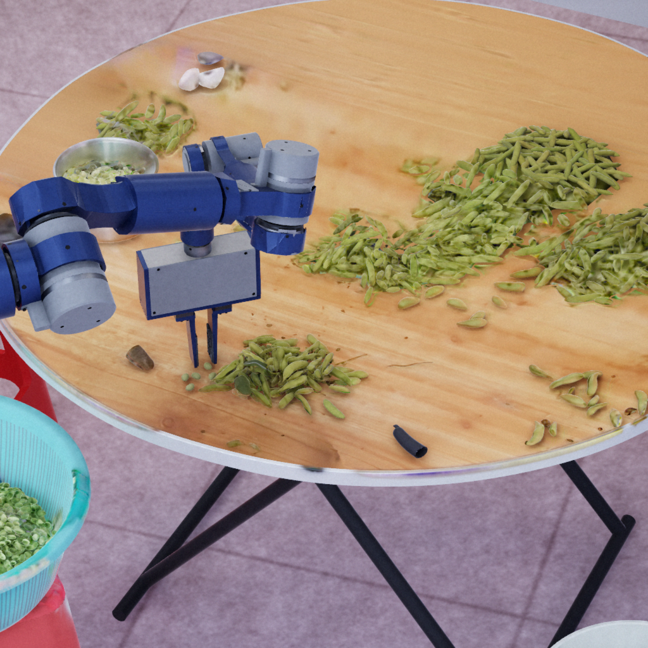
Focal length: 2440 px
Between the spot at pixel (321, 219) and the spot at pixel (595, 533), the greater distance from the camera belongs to the spot at pixel (595, 533).
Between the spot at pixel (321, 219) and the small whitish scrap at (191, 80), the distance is forty centimetres.
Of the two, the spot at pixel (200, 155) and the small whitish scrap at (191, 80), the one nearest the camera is the spot at pixel (200, 155).
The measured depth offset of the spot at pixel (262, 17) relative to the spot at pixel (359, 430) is eighty-one centimetres.
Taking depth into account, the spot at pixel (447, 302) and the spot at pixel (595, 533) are eighty-six centimetres apart.
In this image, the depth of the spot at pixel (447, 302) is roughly three hundred thirty-six centimetres.
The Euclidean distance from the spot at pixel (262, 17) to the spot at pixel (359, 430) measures one hundred four centimetres.
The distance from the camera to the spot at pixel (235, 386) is three hundred twenty centimetres.
